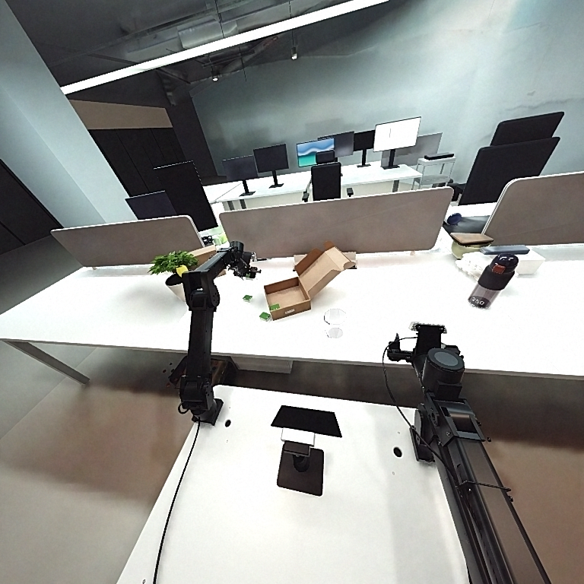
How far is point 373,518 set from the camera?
40.2 cm

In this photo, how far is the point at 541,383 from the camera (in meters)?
1.18

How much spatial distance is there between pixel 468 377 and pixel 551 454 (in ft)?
1.35

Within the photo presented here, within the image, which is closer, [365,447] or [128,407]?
[365,447]

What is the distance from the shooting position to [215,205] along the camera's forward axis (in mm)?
1749

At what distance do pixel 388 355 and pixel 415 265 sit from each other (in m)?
0.70

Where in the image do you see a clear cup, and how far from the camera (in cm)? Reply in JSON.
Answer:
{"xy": [338, 318], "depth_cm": 76.1}

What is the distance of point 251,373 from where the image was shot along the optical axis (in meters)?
1.51

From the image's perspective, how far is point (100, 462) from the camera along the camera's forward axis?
1.20m

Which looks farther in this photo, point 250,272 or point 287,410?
point 250,272

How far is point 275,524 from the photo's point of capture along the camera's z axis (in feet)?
1.36

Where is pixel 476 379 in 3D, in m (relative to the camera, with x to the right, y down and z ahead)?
(1.186, 0.565, 1.244)

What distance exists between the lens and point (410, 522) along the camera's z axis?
39.2 cm

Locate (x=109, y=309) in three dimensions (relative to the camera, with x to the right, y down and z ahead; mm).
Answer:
(-1082, 101, 1144)

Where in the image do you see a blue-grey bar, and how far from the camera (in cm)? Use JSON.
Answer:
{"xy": [486, 250], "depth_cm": 88.2}

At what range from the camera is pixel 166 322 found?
97.5 cm

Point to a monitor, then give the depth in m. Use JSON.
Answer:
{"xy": [177, 181], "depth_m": 1.396}

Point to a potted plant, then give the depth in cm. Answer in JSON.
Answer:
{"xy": [161, 265], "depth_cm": 93.5}

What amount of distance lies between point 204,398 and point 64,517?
55.83 inches

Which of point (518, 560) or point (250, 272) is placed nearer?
point (518, 560)

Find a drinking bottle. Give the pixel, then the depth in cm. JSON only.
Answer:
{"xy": [507, 263], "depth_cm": 63.7}

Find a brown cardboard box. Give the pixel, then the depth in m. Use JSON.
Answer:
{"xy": [324, 263], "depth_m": 0.916}

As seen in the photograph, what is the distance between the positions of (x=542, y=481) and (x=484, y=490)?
1.21 m
